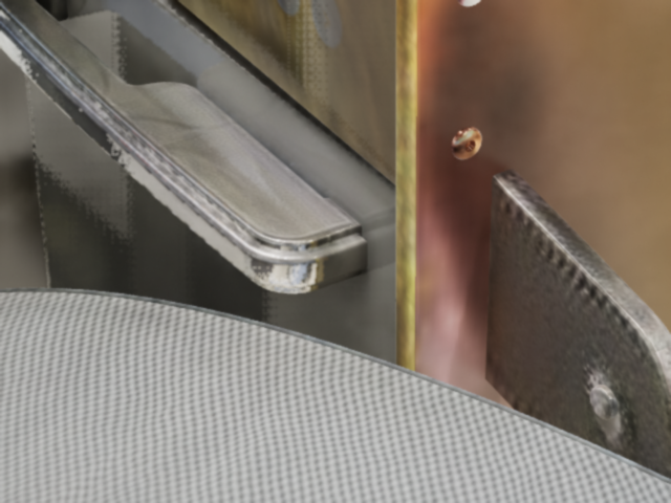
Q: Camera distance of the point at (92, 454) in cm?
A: Along the camera's viewing axis, the point at (92, 454) is 48.3 cm out.
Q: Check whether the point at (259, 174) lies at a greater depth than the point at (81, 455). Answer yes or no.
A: yes
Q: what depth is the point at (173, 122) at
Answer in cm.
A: The distance between the lens and the point at (173, 122) is 67.5 cm.
